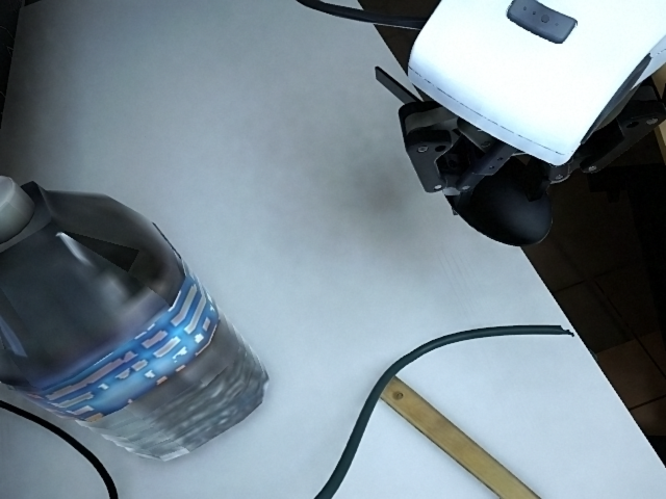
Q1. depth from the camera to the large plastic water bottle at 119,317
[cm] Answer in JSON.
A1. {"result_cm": 38.9}

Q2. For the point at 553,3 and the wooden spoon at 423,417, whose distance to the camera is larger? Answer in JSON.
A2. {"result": "wooden spoon at 423,417"}

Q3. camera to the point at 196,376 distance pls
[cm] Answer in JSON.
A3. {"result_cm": 46.8}

